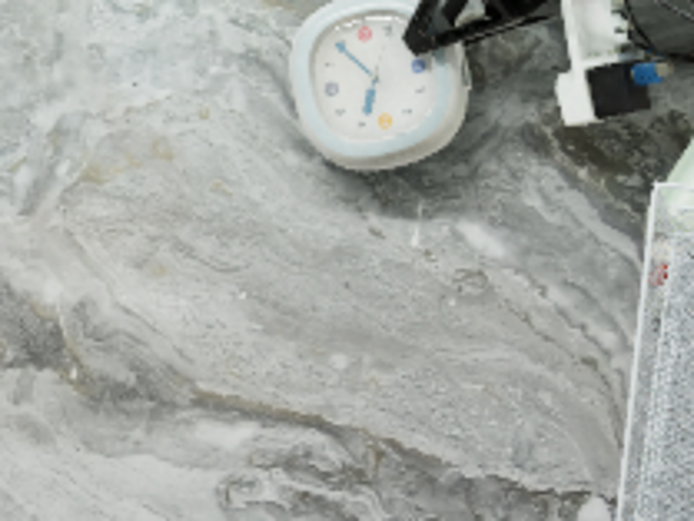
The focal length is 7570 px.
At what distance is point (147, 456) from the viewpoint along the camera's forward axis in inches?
177.74

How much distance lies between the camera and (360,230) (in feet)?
14.883

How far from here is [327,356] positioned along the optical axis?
14.837 feet

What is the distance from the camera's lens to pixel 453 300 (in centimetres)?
452.6

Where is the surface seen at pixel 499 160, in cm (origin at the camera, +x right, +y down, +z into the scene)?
(9.2, -6.0, 454.1)

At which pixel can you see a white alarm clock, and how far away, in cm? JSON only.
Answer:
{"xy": [360, 111], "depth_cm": 450.0}

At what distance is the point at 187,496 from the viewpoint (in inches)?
177.52

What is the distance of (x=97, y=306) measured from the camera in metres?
4.534

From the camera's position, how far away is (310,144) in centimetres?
454.8

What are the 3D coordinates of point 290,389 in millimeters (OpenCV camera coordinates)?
(-34, 77, 4519)

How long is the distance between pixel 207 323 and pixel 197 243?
0.049 m

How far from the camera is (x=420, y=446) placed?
177.53 inches

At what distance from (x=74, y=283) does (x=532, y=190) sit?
280 millimetres

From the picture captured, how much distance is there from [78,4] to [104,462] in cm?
28.1

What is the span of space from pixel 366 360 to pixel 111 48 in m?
0.246
